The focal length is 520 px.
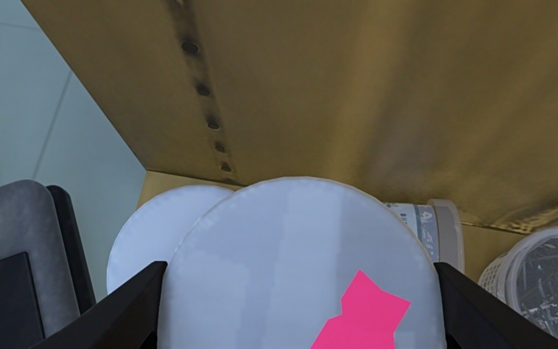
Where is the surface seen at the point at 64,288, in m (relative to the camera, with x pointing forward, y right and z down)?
(0.831, -0.343, 0.182)

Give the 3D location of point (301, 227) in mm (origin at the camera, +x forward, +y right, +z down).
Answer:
(107, 5, 11)

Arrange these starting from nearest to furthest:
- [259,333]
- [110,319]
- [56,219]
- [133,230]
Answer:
[110,319]
[259,333]
[133,230]
[56,219]

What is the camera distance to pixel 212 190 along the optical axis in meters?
0.175

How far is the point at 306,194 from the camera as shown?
0.110m

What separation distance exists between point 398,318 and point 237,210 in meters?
0.039

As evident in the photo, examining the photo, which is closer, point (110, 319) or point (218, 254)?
point (110, 319)

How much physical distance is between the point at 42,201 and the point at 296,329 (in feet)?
2.859

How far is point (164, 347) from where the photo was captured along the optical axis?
0.101 metres

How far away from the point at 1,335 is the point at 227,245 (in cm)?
81.6

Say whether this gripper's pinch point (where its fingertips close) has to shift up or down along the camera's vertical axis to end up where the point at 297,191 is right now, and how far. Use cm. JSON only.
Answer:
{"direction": "up", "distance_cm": 2.0}

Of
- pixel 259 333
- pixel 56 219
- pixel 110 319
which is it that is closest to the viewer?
pixel 110 319

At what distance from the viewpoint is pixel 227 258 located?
4.17 inches

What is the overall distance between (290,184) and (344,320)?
0.098 feet

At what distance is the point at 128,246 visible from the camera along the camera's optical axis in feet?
0.555

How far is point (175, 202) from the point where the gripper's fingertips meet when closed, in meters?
0.074

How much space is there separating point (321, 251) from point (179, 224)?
7.8 cm

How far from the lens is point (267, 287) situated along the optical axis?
10.4 centimetres

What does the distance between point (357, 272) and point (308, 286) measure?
0.010m

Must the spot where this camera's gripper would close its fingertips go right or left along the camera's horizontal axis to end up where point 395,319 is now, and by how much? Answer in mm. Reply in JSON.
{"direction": "right", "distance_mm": 18}

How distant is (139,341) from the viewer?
9.1 cm

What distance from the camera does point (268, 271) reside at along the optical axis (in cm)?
10.5

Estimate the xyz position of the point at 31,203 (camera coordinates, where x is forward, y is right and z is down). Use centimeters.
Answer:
(85.8, -40.9, 4.8)

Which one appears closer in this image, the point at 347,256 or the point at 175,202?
the point at 347,256

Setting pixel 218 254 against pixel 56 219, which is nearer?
pixel 218 254

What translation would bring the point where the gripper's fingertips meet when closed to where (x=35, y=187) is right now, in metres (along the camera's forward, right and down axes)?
(0.764, -0.417, -0.002)

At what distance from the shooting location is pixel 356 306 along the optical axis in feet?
0.333
